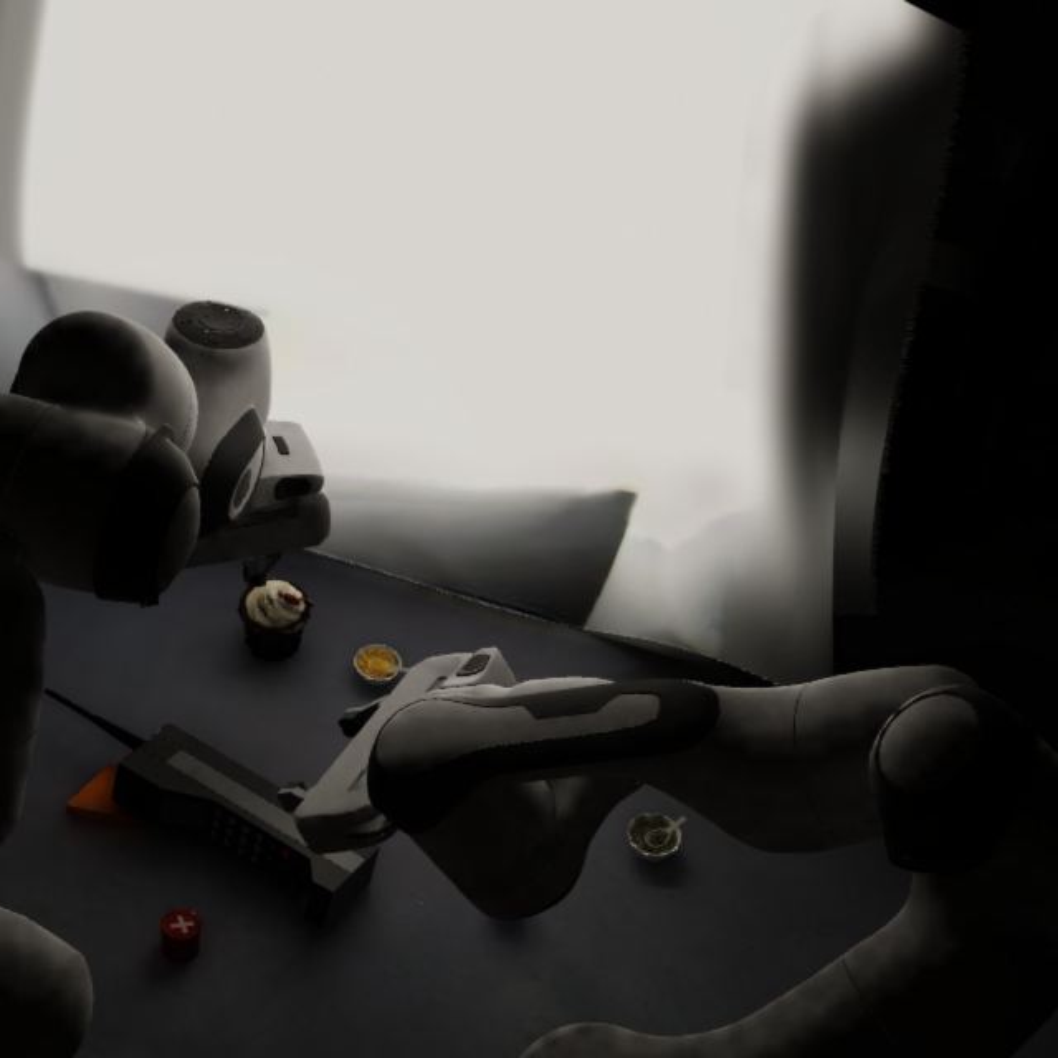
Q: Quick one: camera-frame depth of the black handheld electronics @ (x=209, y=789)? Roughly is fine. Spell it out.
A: Two hundred sixty-nine centimetres.
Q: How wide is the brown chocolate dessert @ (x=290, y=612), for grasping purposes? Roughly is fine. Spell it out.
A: Six centimetres.
